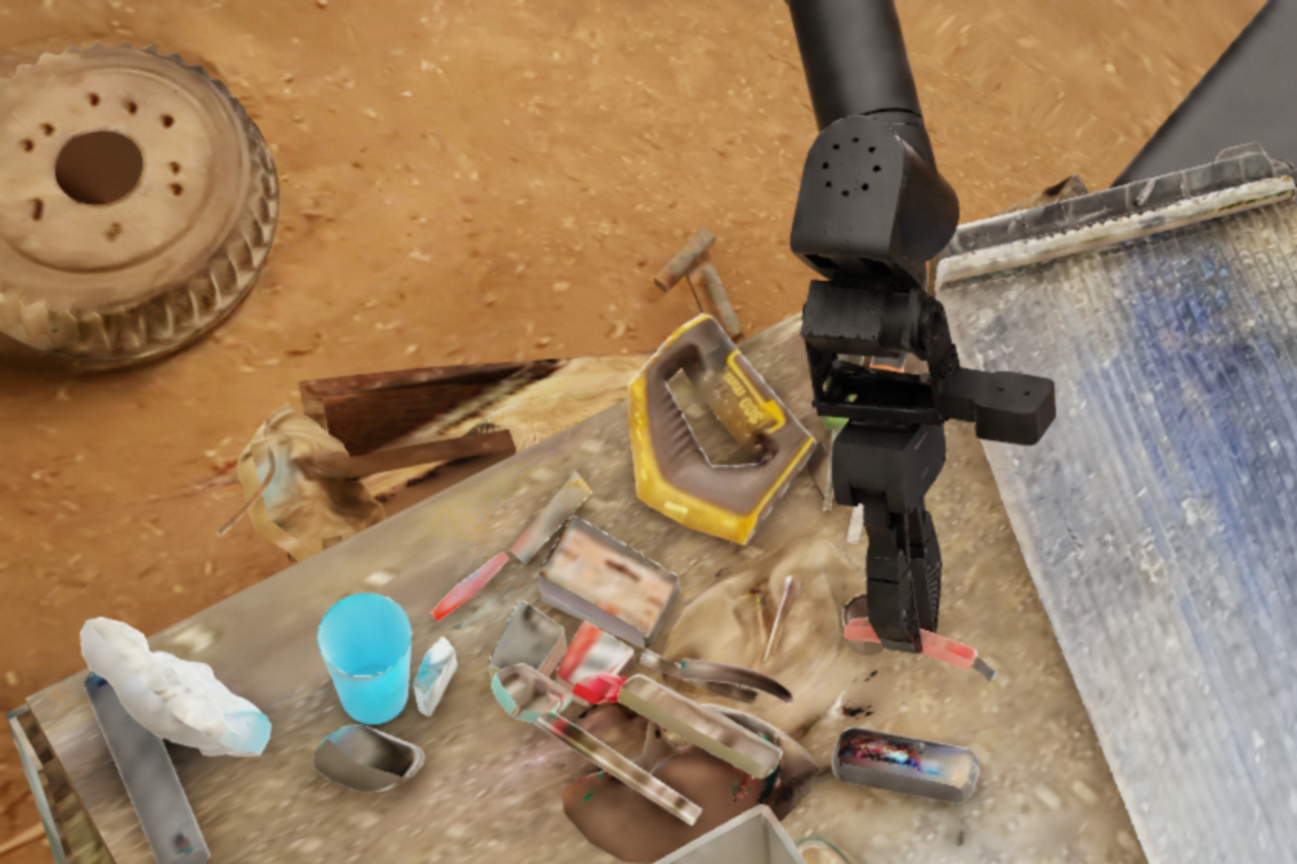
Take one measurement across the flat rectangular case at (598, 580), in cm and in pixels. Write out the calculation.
Actual size: about 10.0 cm
Edges: (549, 552), (665, 620)
Size in pixels = sqrt((665 - 549)^2 + (620 - 552)^2) = 134 px
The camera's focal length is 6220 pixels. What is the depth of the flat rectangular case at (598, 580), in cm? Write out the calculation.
Distance from the camera = focal length * actual size / size in pixels = 6220 * 10.0 / 134 = 464.2 cm
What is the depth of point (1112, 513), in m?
4.581
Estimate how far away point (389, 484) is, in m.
5.227
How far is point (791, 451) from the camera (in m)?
4.637
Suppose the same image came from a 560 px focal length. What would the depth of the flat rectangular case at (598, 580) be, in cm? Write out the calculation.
Distance from the camera = focal length * actual size / size in pixels = 560 * 10.0 / 134 = 41.8 cm
